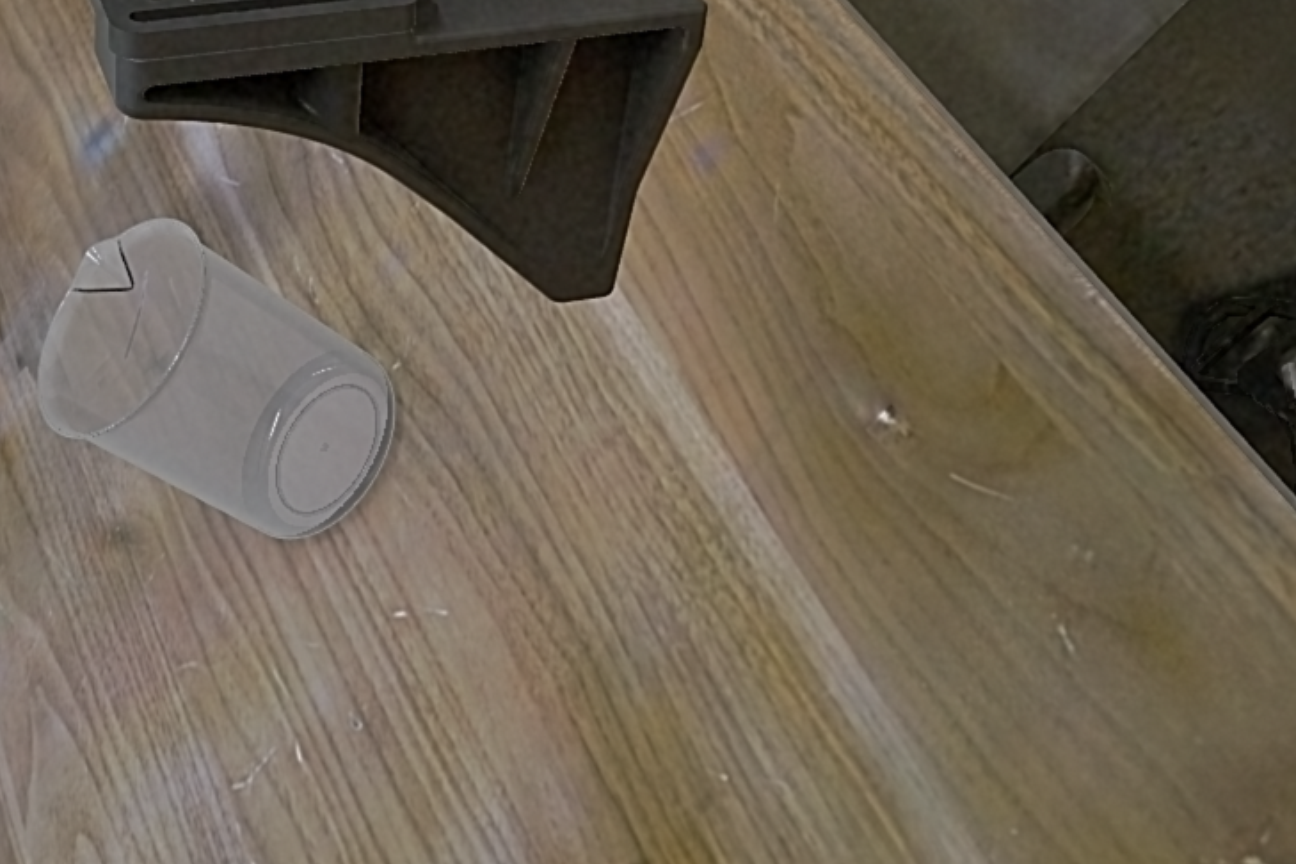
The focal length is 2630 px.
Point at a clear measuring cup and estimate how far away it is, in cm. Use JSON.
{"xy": [116, 358], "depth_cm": 86.1}
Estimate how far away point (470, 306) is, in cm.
86.1
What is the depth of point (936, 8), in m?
1.817
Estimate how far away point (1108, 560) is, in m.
0.642
